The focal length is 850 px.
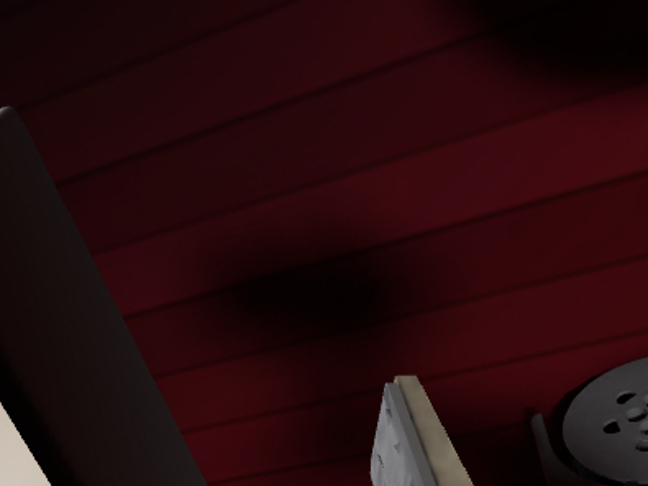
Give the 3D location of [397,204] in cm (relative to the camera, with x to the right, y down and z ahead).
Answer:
(7.0, -3.7, 89.4)

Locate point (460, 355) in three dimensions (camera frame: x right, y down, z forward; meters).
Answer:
(0.145, 0.126, 0.974)

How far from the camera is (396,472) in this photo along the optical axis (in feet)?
0.51

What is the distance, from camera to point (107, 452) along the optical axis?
83.7cm

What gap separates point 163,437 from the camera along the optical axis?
3.226 ft

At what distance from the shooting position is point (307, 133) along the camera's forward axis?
33.95 inches

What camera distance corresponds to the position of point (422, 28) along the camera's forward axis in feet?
2.68

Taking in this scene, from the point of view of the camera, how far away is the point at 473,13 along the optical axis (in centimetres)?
81.1

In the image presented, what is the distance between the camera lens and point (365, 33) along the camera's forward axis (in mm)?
819

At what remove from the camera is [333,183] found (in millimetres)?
885

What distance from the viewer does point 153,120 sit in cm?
85.9
